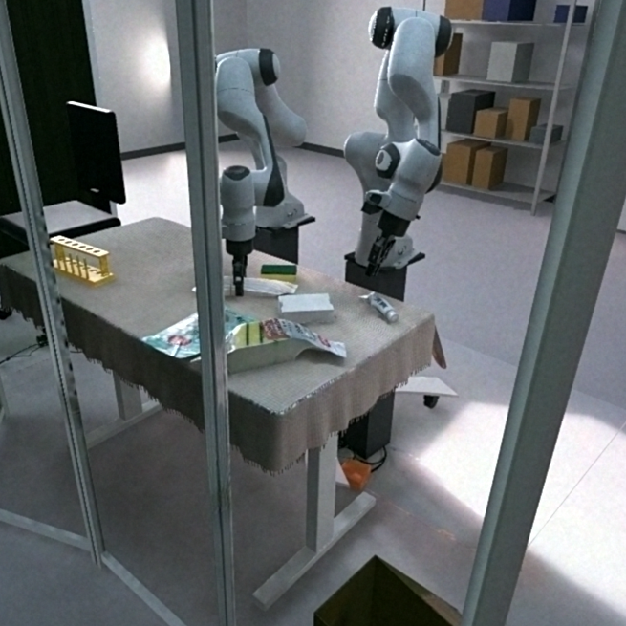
### At what distance from the camera does the surface at x=449, y=28 appear, in metres?
1.56

### Range to the white box at x=300, y=310, in metres?
1.52

### Depth of the yellow test tube rack at x=80, y=270 from the viewer, in metres?
1.73

### Determine whether the surface at x=439, y=614 is positioned at a distance of less than 0.55 metres from the camera. Return a boolean.
False

### In this picture, how far from the camera is the surface at x=377, y=405, in metres?
2.09

### From the yellow test tube rack at x=80, y=270, how far is the white box at x=300, y=310, in metres?
0.68

### What's the distance to the surface at x=380, y=613 from the camera position, in metres?
1.47

### Please report the distance between the lens and the surface at x=371, y=284. Give it in metres.
1.87

